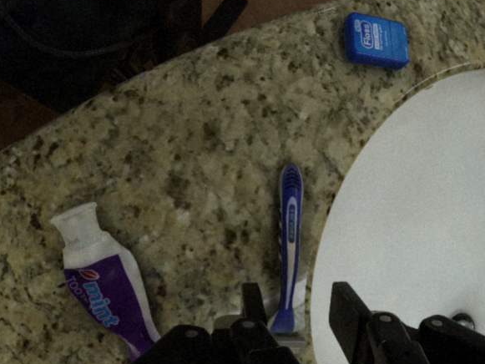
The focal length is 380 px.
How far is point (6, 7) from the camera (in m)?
0.359
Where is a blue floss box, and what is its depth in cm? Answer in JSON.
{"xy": [381, 32], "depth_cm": 24.8}
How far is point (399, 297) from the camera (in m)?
0.413
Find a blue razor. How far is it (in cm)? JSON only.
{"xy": [292, 226], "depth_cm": 24.3}
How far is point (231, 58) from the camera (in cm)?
25.8
